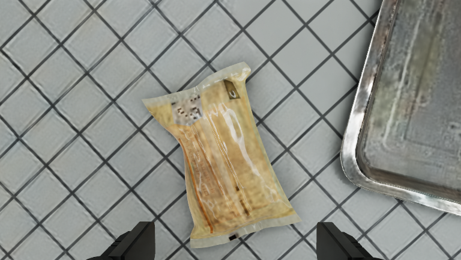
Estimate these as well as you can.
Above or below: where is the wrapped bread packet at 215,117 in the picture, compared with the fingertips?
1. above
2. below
1
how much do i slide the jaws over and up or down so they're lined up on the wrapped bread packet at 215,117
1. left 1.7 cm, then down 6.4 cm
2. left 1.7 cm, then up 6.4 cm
2
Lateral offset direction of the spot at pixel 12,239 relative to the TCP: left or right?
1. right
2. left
2
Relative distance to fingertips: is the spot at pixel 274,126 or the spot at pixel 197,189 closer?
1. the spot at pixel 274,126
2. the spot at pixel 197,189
2
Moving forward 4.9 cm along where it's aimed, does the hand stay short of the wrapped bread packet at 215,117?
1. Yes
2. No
1
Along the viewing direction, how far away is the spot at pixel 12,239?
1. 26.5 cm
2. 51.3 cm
1
